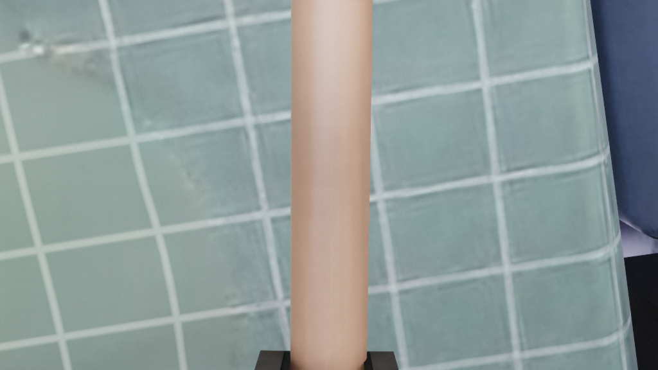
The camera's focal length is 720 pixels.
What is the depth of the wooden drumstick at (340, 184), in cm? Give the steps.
True size: about 1.6 cm
Edges: (290, 184), (370, 185)
Size in the image = sqrt((370 - 290)^2 + (185 - 184)^2) = 80 px
Depth = focal length * true size / size in the image = 720 * 1.6 / 80 = 14.4 cm
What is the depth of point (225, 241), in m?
0.298
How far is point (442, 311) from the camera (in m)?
0.304
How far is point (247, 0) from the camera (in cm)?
28.0
